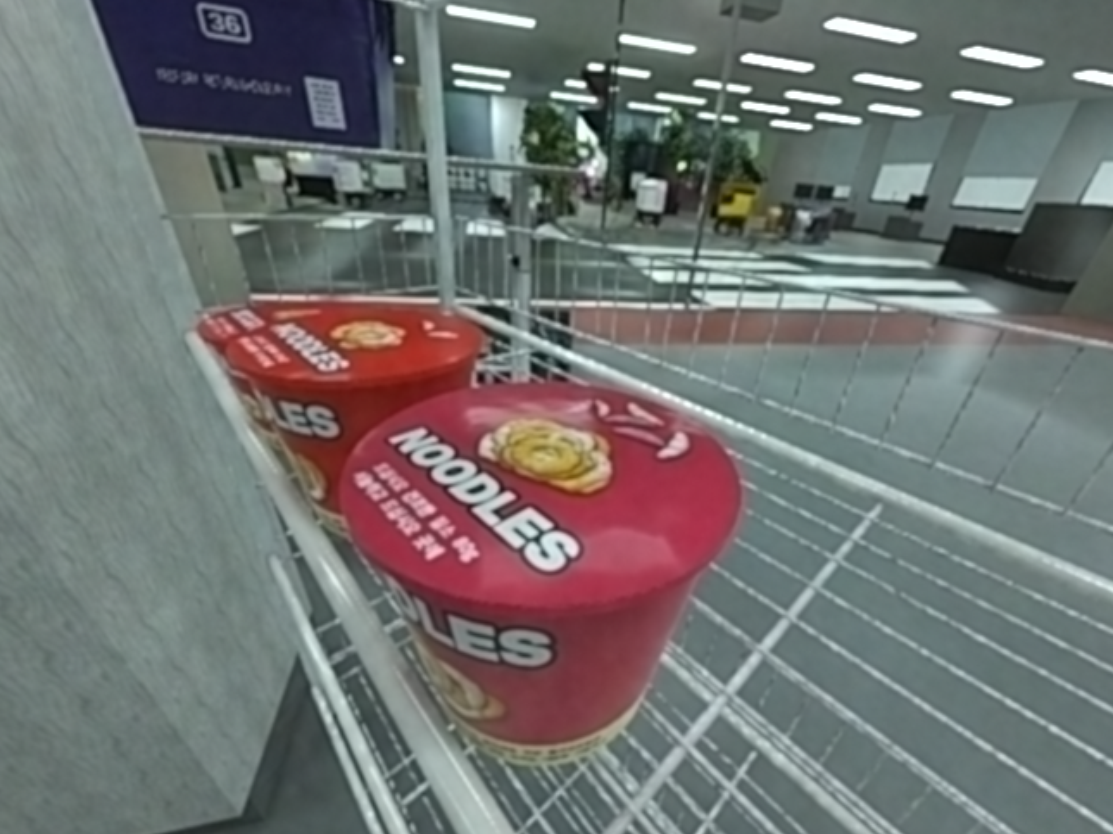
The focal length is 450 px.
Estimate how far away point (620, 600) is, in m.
0.076
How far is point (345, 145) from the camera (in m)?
0.952
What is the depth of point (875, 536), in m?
1.161
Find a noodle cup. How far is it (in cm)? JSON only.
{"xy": [603, 525], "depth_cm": 9.1}
